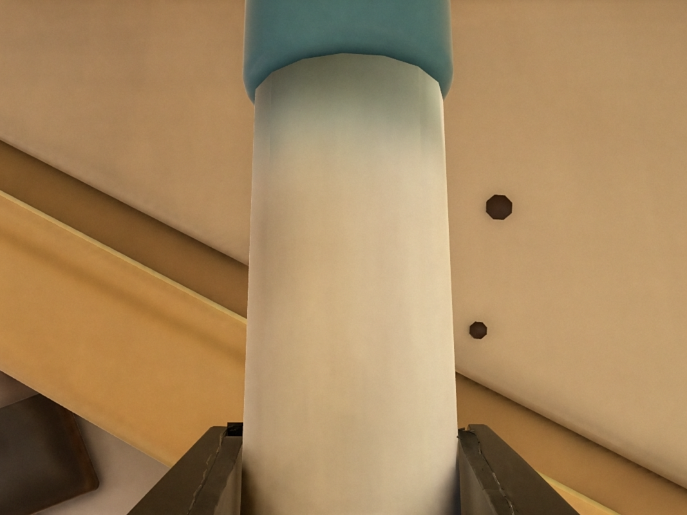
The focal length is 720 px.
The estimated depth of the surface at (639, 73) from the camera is 19 centimetres.
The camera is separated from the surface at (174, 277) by 19 centimetres.
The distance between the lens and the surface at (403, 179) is 9 centimetres.
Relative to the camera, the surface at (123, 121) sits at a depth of 19 centimetres.
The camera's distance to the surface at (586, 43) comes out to 19 centimetres.
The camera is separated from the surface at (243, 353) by 18 centimetres.
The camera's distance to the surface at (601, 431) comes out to 17 centimetres.
